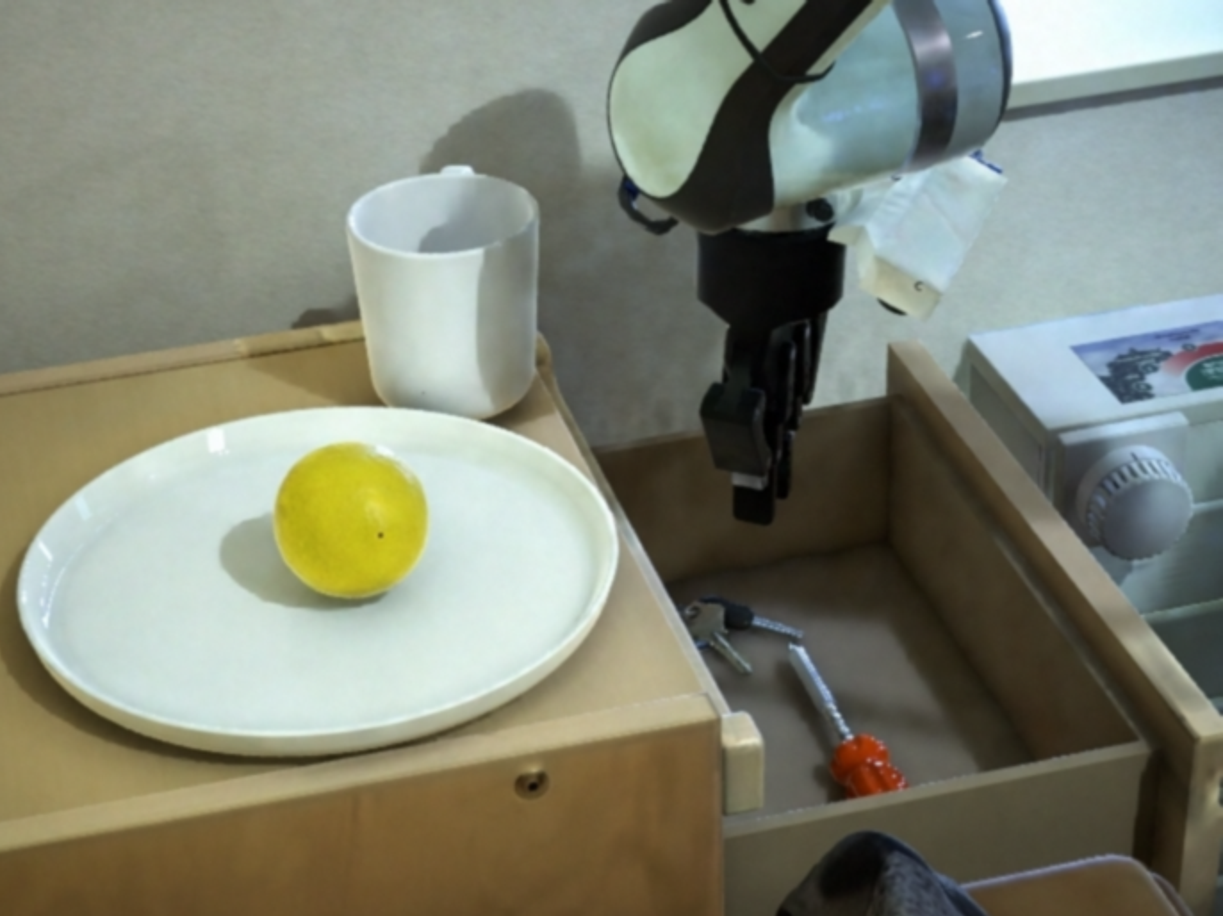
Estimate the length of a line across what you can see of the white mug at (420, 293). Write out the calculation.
Actual size ≈ 8.7 cm
Edge pixels: (356, 293), (536, 293)
Size in the image = 536 - 356 = 180 px
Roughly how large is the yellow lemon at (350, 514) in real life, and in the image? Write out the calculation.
Actual size ≈ 6.7 cm
Edge pixels: (343, 442), (358, 596)
Size in the image = √((358 - 343)² + (596 - 442)²) = 155 px
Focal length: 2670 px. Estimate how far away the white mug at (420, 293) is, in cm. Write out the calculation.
Depth = focal length · actual size / size in the image = 2670 · 8.7 / 180 = 129.0 cm
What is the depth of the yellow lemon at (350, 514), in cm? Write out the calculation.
Depth = focal length · actual size / size in the image = 2670 · 6.7 / 155 = 115.4 cm
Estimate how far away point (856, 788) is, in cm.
129.7
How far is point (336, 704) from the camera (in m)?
1.10
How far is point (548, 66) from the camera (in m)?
1.47
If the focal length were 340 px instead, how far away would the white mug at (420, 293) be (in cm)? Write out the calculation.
Depth = focal length · actual size / size in the image = 340 · 8.7 / 180 = 16.4 cm
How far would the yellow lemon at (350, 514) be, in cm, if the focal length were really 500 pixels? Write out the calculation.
Depth = focal length · actual size / size in the image = 500 · 6.7 / 155 = 21.6 cm
